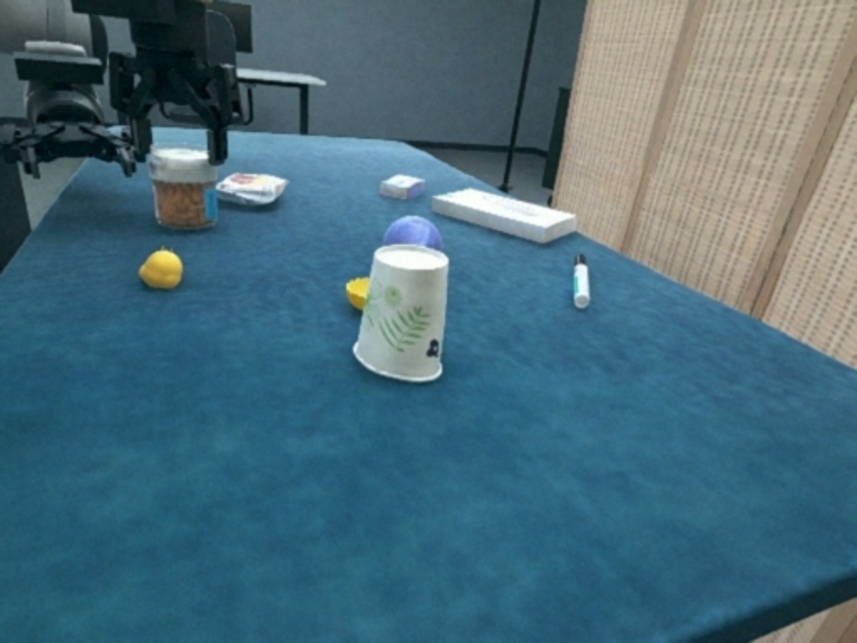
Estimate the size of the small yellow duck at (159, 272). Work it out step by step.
Actual span ≈ 3.4 cm
Edge pixels: (148, 284), (177, 256)
Span in the image = √((177 − 148)² + (284 − 256)²) = 40 px
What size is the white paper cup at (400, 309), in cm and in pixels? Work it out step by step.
Actual span ≈ 10.1 cm
Edge pixels: (396, 378), (405, 244)
Span in the image = √((405 − 396)² + (378 − 244)²) = 134 px
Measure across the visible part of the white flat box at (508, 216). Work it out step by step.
Actual span ≈ 21.2 cm
Edge pixels: (432, 197), (572, 232)
Span in the image = √((572 − 432)² + (232 − 197)²) = 144 px
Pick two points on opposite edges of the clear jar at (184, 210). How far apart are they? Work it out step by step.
Actual span ≈ 5.3 cm
Edge pixels: (184, 182), (184, 229)
Span in the image = 229 − 182 = 47 px
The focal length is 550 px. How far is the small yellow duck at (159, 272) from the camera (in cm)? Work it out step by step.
Depth = focal length × actual span ÷ span in the image = 550 × 3.4 ÷ 40 = 46.8 cm
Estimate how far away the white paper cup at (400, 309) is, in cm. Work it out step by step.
Depth = focal length × actual span ÷ span in the image = 550 × 10.1 ÷ 134 = 41.5 cm
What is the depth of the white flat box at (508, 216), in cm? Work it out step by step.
Depth = focal length × actual span ÷ span in the image = 550 × 21.2 ÷ 144 = 81.0 cm
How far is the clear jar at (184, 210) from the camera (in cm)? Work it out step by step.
Depth = focal length × actual span ÷ span in the image = 550 × 5.3 ÷ 47 = 62.0 cm
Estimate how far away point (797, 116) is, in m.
1.02
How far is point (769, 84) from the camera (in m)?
1.08
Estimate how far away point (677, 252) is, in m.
1.32
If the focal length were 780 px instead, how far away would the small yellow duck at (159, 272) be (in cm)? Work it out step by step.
Depth = focal length × actual span ÷ span in the image = 780 × 3.4 ÷ 40 = 66.3 cm
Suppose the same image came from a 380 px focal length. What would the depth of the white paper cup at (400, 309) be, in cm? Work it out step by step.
Depth = focal length × actual span ÷ span in the image = 380 × 10.1 ÷ 134 = 28.6 cm
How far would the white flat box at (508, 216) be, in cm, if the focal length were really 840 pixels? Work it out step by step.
Depth = focal length × actual span ÷ span in the image = 840 × 21.2 ÷ 144 = 123.7 cm
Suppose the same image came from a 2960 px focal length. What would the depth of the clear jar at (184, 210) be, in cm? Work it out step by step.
Depth = focal length × actual span ÷ span in the image = 2960 × 5.3 ÷ 47 = 333.8 cm
